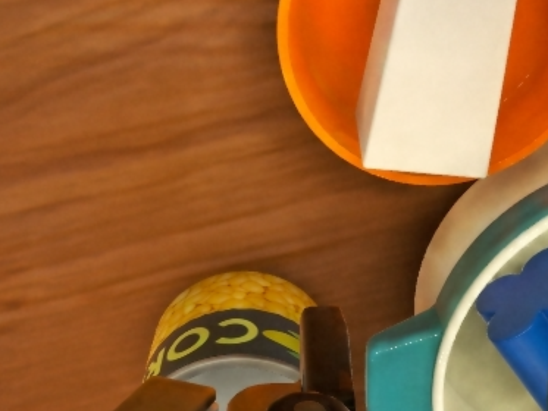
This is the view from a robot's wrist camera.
Can you see whether the corn can near (212, 303) or the spot at pixel (451, 77) is farther from the camera? -> corn can near (212, 303)
Check if the spot at pixel (25, 341) is closer to camera than the spot at pixel (294, 38). -> No.
Need the closer of the spot at pixel (356, 354) and the spot at pixel (532, 320) to the camera. -> spot at pixel (532, 320)
Along the viewing direction, how far away is the spot at pixel (481, 119)? (Unit: m) Digits only. -> 0.241
What's the spatial distance between the corn can near (212, 303) and the spot at pixel (503, 238)? (Unit: m) Digits only. -> 0.094
What's the range from the camera to the spot at pixel (503, 238)? (Unit: m) Digits only. -> 0.240
